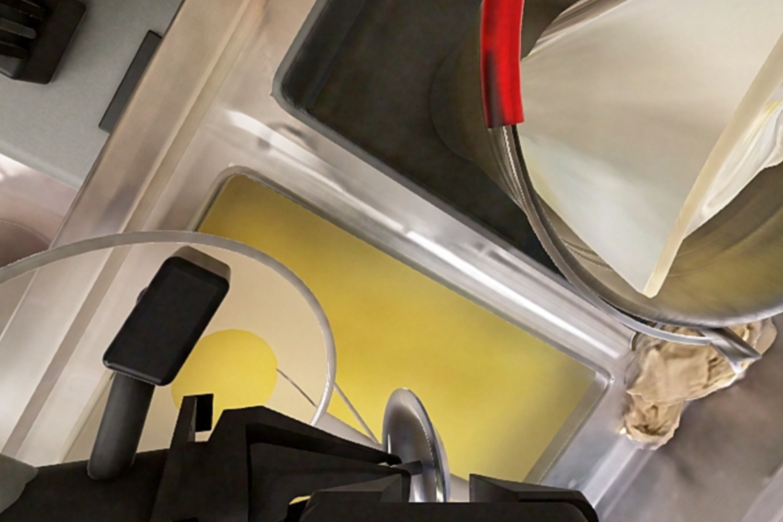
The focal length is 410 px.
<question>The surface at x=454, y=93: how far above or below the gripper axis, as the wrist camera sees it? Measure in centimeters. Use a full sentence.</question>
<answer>Aligning the fingers with the surface at x=454, y=93, as seen in the wrist camera, takes a vertical move of 26.5 centimeters up.</answer>
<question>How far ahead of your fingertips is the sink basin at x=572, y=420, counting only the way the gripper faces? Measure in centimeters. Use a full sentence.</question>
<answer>Only counting the approach direction, the sink basin at x=572, y=420 is forward of the fingertip plane by 26.3 centimeters.</answer>
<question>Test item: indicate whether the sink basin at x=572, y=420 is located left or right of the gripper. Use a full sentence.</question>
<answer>With respect to the fingers, the sink basin at x=572, y=420 is located on the right.</answer>
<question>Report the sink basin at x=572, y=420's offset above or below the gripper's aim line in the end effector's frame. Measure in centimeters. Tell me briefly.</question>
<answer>Move the gripper 6.0 centimeters down.</answer>
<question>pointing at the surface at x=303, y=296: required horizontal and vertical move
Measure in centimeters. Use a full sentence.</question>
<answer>To point right at the surface at x=303, y=296, I need to shift 9.3 centimeters to the left and 7.5 centimeters up.</answer>
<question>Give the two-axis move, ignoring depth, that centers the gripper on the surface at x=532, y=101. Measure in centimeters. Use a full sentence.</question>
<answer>Lining the jaws up with the surface at x=532, y=101 requires a translation of 8.4 centimeters to the right and 22.8 centimeters up.</answer>
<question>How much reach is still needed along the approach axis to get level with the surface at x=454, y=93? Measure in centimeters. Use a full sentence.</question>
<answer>Projected onto the approach axis, the distance from the fingertips to the surface at x=454, y=93 comes to 19.2 centimeters.</answer>
